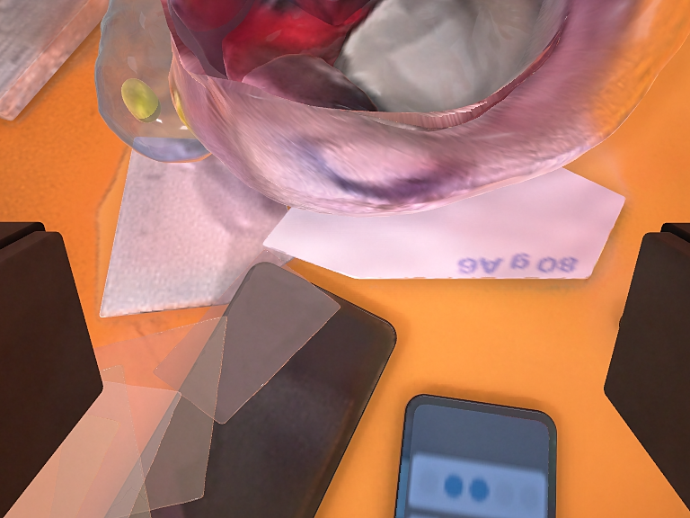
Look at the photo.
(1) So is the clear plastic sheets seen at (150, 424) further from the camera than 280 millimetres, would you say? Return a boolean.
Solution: false
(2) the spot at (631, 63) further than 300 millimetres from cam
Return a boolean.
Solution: false
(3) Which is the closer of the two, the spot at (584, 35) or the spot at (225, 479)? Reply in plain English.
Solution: In this photo, of the spot at (584, 35) and the spot at (225, 479), the one closer to the camera is the spot at (584, 35).
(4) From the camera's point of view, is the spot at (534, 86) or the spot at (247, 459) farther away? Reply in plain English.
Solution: Of the spot at (247, 459) and the spot at (534, 86), the one sitting further away is the spot at (247, 459).
